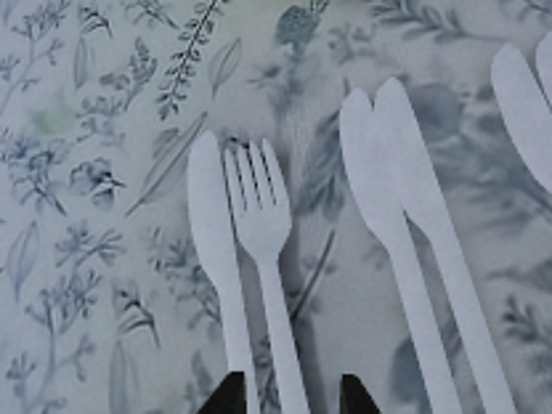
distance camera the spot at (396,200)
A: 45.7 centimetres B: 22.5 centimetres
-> B
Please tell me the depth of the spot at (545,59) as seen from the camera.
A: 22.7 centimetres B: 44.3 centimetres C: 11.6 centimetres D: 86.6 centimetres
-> A
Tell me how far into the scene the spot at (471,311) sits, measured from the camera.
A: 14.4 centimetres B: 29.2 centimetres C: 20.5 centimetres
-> C
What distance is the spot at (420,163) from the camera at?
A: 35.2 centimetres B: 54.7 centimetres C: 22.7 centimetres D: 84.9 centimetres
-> C
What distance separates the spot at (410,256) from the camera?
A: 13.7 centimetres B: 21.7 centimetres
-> B
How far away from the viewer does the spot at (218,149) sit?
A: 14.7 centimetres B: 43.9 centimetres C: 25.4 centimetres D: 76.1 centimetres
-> C
